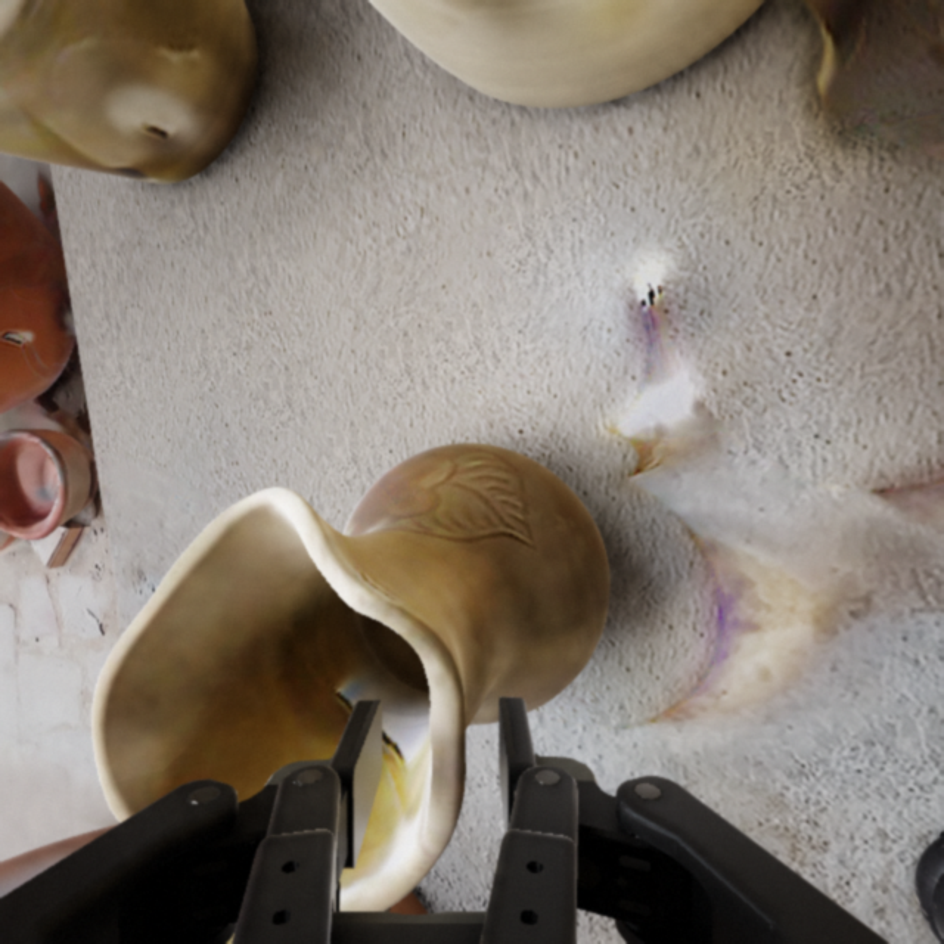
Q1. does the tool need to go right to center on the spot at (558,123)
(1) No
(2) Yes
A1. 2

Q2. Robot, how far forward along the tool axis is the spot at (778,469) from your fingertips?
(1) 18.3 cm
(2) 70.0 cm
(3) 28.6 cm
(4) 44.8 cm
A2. 1

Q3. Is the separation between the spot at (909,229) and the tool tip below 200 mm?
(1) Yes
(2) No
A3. 2

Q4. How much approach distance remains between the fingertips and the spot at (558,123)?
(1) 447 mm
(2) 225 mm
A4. 2

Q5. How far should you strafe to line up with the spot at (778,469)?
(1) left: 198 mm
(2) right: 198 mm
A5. 2

